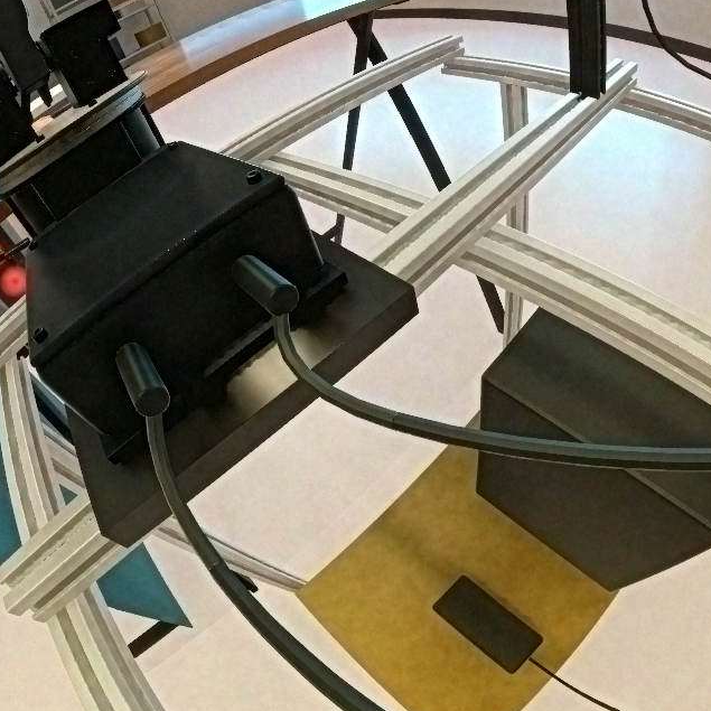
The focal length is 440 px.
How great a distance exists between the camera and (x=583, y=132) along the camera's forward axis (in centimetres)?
21.9

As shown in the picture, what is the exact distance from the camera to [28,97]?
150 millimetres

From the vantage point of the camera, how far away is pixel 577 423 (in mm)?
307

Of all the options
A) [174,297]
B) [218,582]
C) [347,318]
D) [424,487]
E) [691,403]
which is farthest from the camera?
[424,487]

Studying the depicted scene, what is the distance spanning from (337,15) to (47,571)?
50.5 centimetres

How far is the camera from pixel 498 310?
0.90 meters

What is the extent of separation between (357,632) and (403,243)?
0.53 m

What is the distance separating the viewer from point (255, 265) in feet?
0.36

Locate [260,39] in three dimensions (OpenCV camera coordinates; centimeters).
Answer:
(-8.6, -29.3, 32.5)

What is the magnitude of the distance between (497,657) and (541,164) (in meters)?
0.51

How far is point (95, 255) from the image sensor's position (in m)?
0.12

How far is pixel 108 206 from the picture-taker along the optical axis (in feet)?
0.46

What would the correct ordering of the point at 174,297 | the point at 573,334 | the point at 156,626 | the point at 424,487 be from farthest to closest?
the point at 156,626
the point at 424,487
the point at 573,334
the point at 174,297

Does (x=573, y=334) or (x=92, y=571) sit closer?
(x=92, y=571)

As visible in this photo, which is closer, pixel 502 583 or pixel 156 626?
pixel 502 583

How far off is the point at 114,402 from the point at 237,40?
0.42m

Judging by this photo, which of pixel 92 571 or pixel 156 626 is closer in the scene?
pixel 92 571

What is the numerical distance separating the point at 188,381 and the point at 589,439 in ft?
0.95

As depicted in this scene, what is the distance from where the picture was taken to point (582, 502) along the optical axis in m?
0.35

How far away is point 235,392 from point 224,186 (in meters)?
0.06

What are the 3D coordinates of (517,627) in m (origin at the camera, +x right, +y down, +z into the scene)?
(0.197, 0.327, 0.432)

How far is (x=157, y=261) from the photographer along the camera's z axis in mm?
101

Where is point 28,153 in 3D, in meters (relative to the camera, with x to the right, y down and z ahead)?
(-0.131, -0.080, 0.127)
